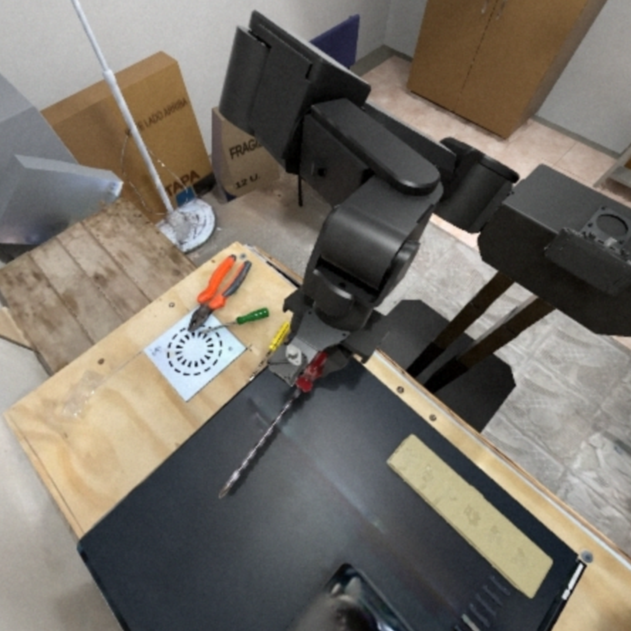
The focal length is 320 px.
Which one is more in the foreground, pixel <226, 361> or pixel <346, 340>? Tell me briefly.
Pixel <346, 340> is the nearer one.

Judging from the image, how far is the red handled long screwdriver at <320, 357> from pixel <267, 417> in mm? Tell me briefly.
I get 115 millimetres.

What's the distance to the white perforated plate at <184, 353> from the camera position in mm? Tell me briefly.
About 639 millimetres from the camera.

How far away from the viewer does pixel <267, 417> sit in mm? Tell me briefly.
It's roughly 415 millimetres from the lens.

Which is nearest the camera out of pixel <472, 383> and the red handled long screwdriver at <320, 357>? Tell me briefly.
Looks like the red handled long screwdriver at <320, 357>.

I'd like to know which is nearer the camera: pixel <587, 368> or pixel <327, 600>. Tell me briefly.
Pretty sure it's pixel <327, 600>.

